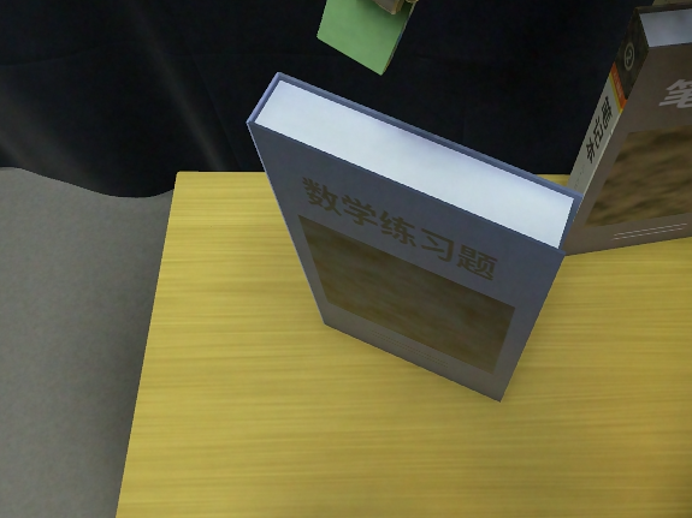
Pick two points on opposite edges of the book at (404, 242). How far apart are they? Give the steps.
Actual span ≈ 16.6 cm
Endpoints: (272, 189), (545, 299)
Span in pixels = √((545 − 272)² + (299 − 189)²) = 294 px
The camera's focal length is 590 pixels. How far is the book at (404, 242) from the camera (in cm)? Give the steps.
Depth = focal length × actual span ÷ span in pixels = 590 × 16.6 ÷ 294 = 33.3 cm
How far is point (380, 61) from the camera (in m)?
0.187
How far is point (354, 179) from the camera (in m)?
0.292
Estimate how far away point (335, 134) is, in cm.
29.4
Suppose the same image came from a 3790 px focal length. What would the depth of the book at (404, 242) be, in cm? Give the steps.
Depth = focal length × actual span ÷ span in pixels = 3790 × 16.6 ÷ 294 = 214.0 cm
